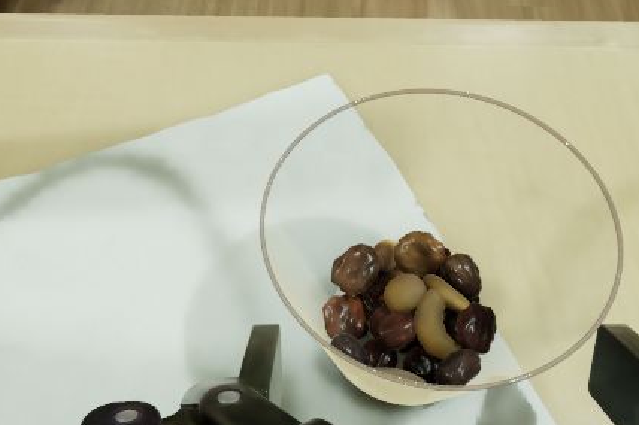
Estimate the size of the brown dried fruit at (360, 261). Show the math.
Actual span ≈ 1.8 cm
Endpoints: (339, 287), (373, 247)
Apparent span = sqrt((373 - 339)^2 + (287 - 247)^2) = 52 px
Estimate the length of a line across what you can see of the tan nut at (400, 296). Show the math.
Actual span ≈ 1.4 cm
Endpoints: (389, 308), (419, 278)
Apparent span = sqrt((419 - 389)^2 + (308 - 278)^2) = 42 px
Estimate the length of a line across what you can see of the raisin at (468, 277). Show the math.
Actual span ≈ 1.6 cm
Endpoints: (445, 258), (482, 288)
Apparent span = sqrt((482 - 445)^2 + (288 - 258)^2) = 48 px
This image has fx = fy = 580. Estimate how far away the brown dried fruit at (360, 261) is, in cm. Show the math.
Distance = focal length * actual span / apparent span = 580 * 1.8 / 52 = 20.1 cm
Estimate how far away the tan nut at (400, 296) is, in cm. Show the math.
Distance = focal length * actual span / apparent span = 580 * 1.4 / 42 = 19.3 cm
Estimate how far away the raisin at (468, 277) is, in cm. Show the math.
Distance = focal length * actual span / apparent span = 580 * 1.6 / 48 = 19.3 cm
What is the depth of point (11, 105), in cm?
25.6
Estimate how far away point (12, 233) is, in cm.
22.0
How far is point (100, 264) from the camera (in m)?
0.21
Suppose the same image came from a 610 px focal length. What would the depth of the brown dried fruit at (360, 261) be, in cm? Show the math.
Distance = focal length * actual span / apparent span = 610 * 1.8 / 52 = 21.1 cm
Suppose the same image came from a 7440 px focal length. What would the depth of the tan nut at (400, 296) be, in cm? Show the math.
Distance = focal length * actual span / apparent span = 7440 * 1.4 / 42 = 248.0 cm
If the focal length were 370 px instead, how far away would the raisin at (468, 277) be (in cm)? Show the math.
Distance = focal length * actual span / apparent span = 370 * 1.6 / 48 = 12.3 cm
